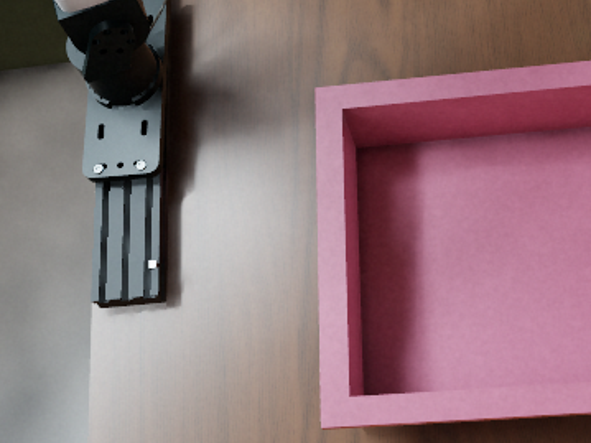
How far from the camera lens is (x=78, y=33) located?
2.619 ft

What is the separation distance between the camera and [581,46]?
0.87 m

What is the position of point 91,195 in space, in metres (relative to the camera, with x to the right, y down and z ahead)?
(-0.361, -0.046, 1.785)

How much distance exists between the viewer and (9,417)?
1664 millimetres

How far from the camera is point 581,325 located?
0.78 metres

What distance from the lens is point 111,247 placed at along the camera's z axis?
0.87 metres

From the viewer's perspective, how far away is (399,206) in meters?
0.85

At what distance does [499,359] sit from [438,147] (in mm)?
198

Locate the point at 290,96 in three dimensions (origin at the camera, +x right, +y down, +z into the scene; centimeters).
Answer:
(-0.4, -11.5, 91.7)

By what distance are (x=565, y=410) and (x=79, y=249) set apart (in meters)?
1.21

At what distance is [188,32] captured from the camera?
96.6cm

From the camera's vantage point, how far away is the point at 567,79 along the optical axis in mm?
778

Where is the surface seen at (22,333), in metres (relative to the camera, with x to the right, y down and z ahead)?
(-0.466, 0.192, 1.715)

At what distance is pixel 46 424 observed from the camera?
1.65 m

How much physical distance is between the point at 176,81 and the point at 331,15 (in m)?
0.16

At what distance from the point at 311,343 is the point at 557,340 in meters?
0.20

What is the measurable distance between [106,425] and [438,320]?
0.29m
